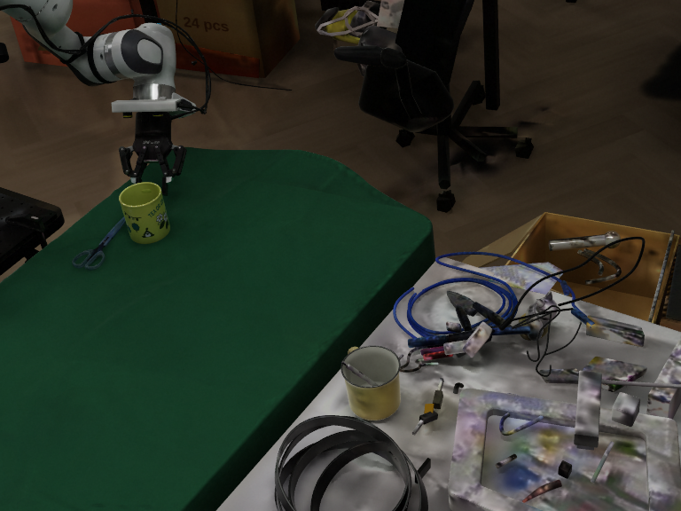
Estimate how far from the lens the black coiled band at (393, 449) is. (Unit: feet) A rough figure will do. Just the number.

5

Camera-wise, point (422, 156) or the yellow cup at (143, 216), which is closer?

yellow cup at (143, 216)

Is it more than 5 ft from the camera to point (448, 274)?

yes

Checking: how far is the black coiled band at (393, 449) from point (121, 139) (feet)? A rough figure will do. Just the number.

8

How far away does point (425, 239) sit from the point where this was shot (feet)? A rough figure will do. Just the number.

7

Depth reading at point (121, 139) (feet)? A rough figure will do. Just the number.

13

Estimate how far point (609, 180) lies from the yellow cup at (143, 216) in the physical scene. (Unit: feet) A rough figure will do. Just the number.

6

